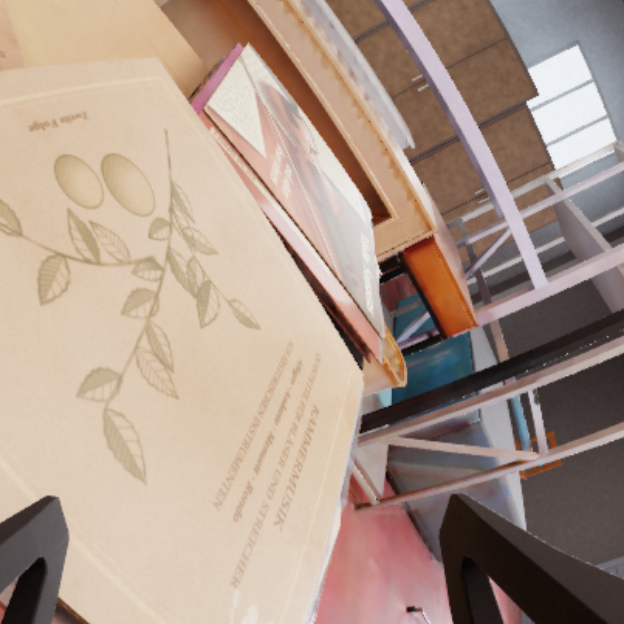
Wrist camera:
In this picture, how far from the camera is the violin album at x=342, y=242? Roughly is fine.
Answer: Roughly 58 cm
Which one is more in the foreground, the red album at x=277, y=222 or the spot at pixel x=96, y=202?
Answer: The spot at pixel x=96, y=202
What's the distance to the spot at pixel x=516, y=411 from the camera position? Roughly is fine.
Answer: Roughly 179 cm
